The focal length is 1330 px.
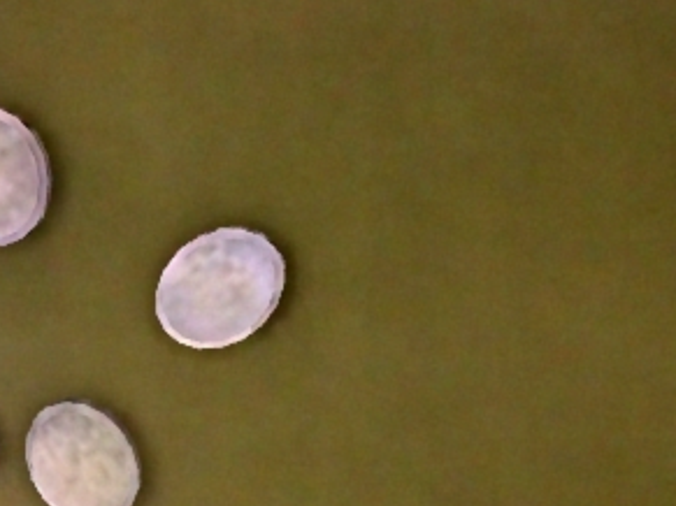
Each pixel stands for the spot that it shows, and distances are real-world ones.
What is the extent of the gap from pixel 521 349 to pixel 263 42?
37 millimetres

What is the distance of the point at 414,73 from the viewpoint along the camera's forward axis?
4.77 inches

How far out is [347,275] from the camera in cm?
12.4

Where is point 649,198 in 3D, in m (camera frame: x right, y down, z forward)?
(0.029, -0.005, 0.123)

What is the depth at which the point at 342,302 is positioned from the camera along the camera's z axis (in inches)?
4.91

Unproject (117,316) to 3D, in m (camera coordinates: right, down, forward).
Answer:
(-0.021, 0.006, 0.125)

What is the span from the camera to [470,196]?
4.84 inches

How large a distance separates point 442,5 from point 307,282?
0.093 feet

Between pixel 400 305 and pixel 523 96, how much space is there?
0.022m

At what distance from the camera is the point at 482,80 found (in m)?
0.121

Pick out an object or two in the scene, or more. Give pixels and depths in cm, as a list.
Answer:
- pale button (238, 270): 12.2 cm

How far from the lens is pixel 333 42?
121mm

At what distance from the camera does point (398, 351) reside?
0.125 m

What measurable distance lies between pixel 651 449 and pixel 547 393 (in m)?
0.011

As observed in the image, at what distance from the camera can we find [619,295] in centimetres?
12.4
